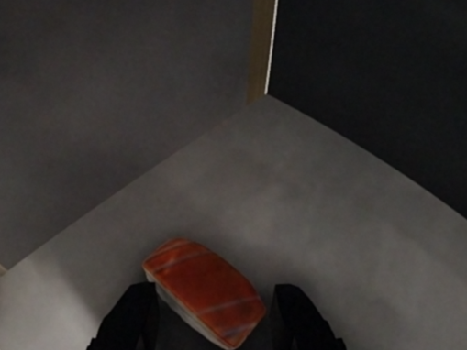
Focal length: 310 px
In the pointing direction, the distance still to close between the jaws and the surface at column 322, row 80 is 12 centimetres.
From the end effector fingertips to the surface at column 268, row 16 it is 19 centimetres.
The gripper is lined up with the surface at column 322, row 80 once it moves 8 centimetres right and 9 centimetres up.
